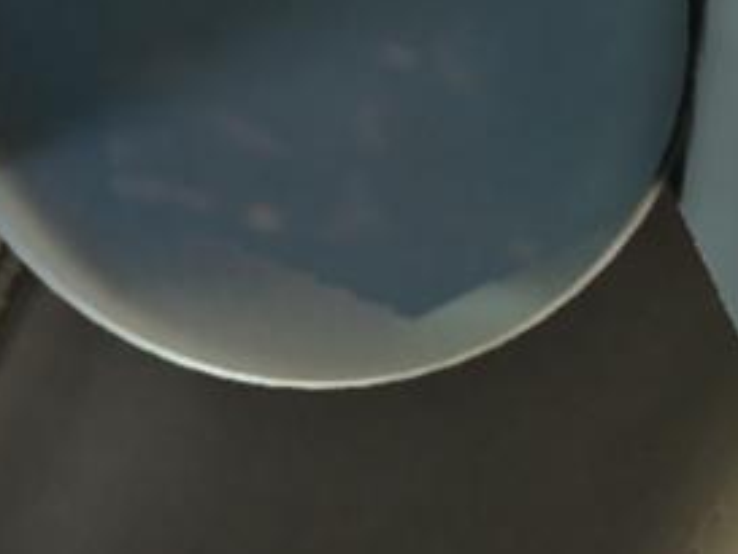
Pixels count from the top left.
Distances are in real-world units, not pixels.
the spot at pixel (x=152, y=371)–the spot at pixel (x=542, y=252) distance ... 2 inches
the spot at pixel (x=701, y=239) range from camera ... 4 inches
the spot at pixel (x=152, y=371) distance from viewpoint ... 6 inches
the spot at pixel (x=358, y=25) observed depth ... 4 inches
